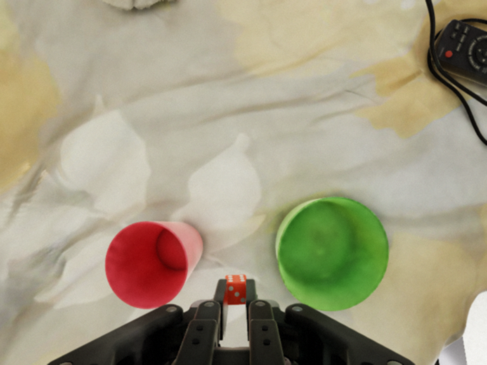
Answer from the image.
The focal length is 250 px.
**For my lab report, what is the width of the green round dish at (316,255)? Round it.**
12 cm

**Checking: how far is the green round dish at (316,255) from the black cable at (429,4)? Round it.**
27 cm

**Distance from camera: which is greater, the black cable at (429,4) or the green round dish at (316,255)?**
the green round dish

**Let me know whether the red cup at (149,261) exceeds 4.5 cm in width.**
yes

